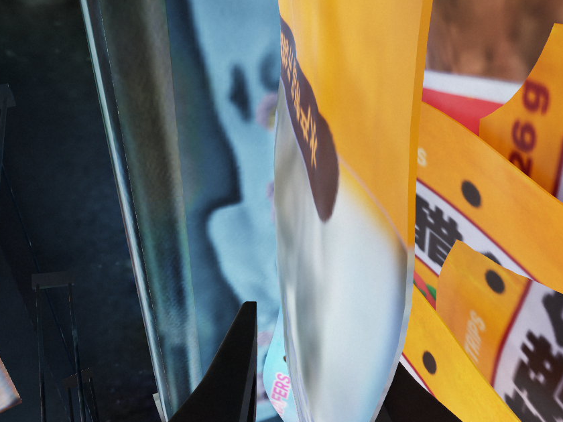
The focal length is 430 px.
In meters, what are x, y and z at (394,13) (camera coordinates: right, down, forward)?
(0.008, -0.014, 0.031)

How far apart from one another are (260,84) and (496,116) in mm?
92

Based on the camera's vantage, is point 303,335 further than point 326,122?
Yes

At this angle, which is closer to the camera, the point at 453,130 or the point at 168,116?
the point at 453,130

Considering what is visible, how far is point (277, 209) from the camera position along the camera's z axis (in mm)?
103

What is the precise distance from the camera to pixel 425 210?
143mm

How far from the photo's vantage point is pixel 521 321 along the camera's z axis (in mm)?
110

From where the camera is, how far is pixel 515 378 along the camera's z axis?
4.69 inches

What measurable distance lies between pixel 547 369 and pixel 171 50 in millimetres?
143

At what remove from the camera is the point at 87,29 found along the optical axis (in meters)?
0.150

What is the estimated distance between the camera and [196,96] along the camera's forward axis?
158 millimetres

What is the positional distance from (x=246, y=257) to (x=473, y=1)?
6.08 inches

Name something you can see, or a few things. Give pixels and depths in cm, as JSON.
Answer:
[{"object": "snack packet", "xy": [340, 7], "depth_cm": 4.3}]

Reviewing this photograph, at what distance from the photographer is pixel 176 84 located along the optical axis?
0.152 meters

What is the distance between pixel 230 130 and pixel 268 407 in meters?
0.200

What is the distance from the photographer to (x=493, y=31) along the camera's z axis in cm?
8.8

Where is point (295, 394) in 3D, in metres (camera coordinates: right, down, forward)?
(0.003, 0.040, 0.095)

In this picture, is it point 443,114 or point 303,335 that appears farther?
point 443,114
